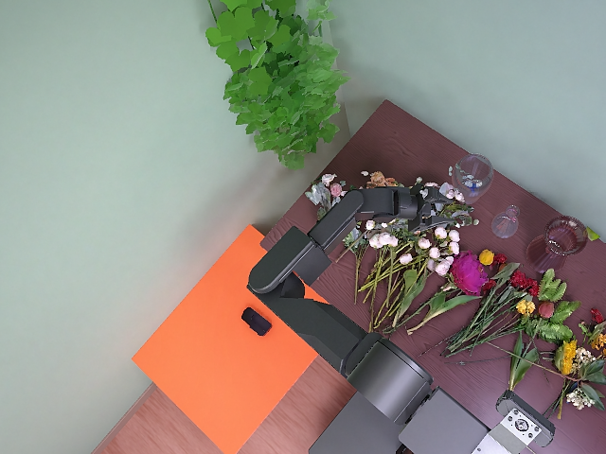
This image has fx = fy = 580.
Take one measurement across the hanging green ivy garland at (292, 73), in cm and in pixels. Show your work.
Physical size ≈ 28.6 cm
Opposite edges: (224, 92), (334, 62)
Size in pixels = sqrt((334 - 224)^2 + (92 - 62)^2) = 114 px
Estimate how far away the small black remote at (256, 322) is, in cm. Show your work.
Physical size ≈ 11.3 cm
Opposite edges: (243, 312), (268, 331)
Size in pixels = sqrt((268 - 243)^2 + (331 - 312)^2) = 31 px
Depth = focal length * physical size / size in pixels = 580 * 11.3 / 31 = 211.4 cm
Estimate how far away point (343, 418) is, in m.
2.07
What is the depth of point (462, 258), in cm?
155.4
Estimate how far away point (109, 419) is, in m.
2.27
